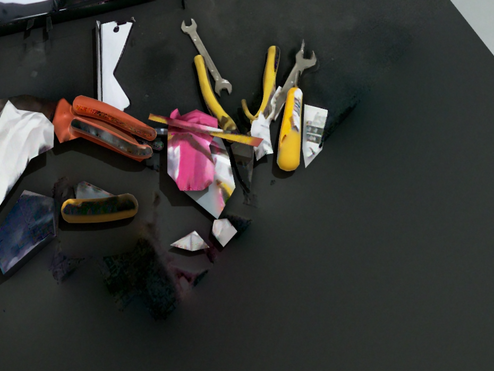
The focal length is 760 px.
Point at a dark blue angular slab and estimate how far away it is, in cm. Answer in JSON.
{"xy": [26, 219], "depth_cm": 92.7}
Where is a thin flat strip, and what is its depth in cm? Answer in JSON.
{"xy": [231, 136], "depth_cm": 91.5}
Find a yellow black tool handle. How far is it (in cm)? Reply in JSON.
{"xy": [105, 213], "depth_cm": 91.6}
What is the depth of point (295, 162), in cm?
92.5
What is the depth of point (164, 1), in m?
1.016
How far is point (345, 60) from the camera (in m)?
0.981
